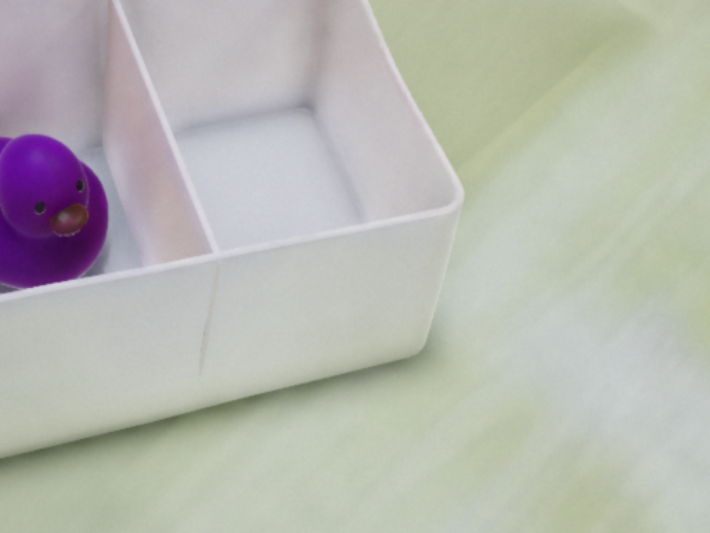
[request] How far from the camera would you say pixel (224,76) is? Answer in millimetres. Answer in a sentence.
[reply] Pixel (224,76) lies at roughly 493mm from the camera.
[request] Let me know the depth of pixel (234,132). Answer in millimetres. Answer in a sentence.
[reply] The distance between the camera and pixel (234,132) comes out to 508mm.
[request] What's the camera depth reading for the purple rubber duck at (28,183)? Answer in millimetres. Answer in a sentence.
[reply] The depth of the purple rubber duck at (28,183) is 422mm.
